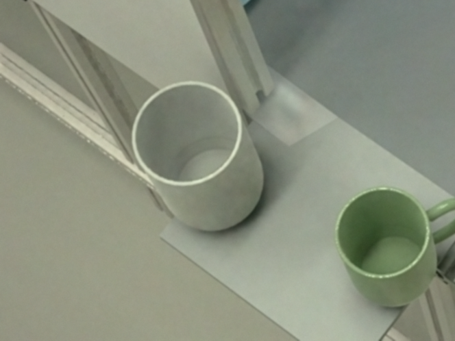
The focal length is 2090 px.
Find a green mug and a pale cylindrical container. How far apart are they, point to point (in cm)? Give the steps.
Green mug: pixel (377, 260), depth ≈ 155.3 cm
Pale cylindrical container: pixel (215, 157), depth ≈ 160.2 cm
Offset in the image plane ≈ 14.3 cm
Depth offset = 160.2 - 155.3 = 4.9 cm
Total distance = √(offset in the image plane² + depth offset²) = √(14.3² + 4.9²) = 15.1 cm
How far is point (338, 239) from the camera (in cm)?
147.2
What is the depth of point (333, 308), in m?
1.548
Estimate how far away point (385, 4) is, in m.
1.646
